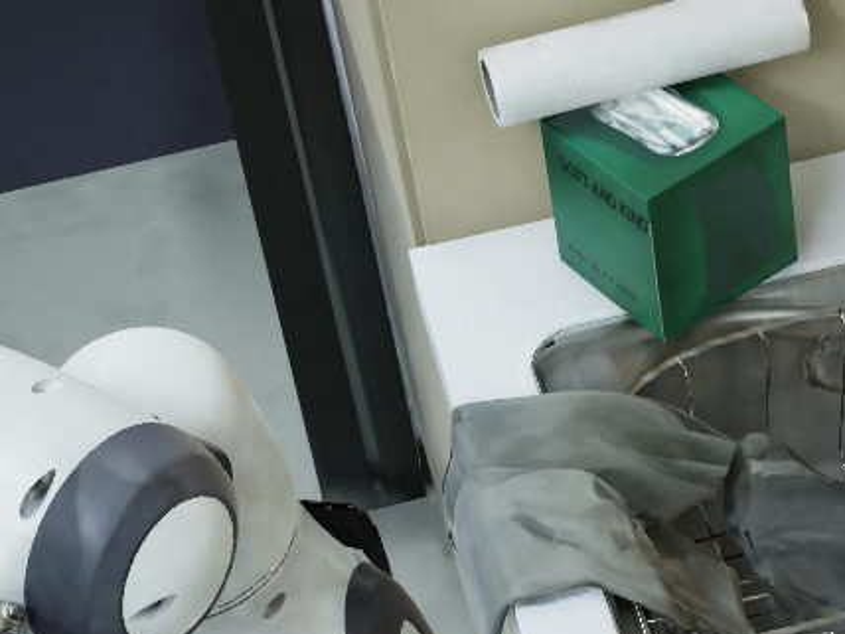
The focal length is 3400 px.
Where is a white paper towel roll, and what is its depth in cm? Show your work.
Pixel: (589, 68)
Endpoints: (485, 90), (805, 9)
Size in the image = √((805 - 485)² + (90 - 9)²) = 330 px
Real size ≈ 22.0 cm
Depth = focal length · real size / size in the image = 3400 · 22.0 / 330 = 226.7 cm
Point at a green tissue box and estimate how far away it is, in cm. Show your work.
Pixel: (664, 218)
Endpoints: (556, 240), (791, 181)
Size in the image = √((791 - 556)² + (240 - 181)²) = 242 px
Real size ≈ 17.0 cm
Depth = focal length · real size / size in the image = 3400 · 17.0 / 242 = 238.8 cm
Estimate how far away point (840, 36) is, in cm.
233.9
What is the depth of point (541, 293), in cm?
231.8
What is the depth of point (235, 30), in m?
3.05
